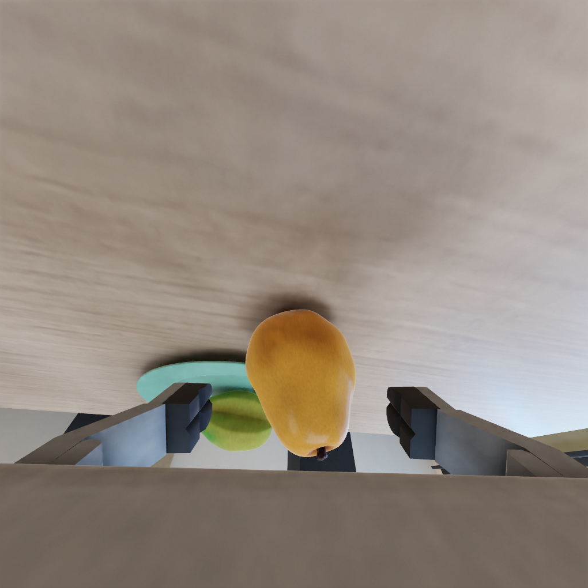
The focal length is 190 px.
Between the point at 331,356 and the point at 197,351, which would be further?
the point at 197,351

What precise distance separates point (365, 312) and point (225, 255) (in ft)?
0.341

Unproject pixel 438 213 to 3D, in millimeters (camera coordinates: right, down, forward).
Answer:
(68, -38, 91)

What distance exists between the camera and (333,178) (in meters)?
0.081

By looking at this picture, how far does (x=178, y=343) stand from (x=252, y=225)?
14.2 centimetres

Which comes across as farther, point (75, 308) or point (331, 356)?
point (75, 308)

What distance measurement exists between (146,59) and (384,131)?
0.081m

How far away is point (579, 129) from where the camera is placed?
70 millimetres

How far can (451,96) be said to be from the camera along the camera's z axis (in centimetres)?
6.4

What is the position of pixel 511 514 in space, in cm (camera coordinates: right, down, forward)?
(3.0, 3.0, 2.7)

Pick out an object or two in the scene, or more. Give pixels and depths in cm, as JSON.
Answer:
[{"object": "orange yellow fruit", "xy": [300, 350], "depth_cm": 9.9}]

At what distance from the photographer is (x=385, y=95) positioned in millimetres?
64

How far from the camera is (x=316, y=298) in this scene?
133 millimetres

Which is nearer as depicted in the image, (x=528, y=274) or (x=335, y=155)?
(x=335, y=155)

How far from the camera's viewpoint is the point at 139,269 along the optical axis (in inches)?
4.60

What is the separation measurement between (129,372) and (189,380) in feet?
0.231

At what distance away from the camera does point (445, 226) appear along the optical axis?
0.095 meters

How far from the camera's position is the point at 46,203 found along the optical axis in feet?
0.295
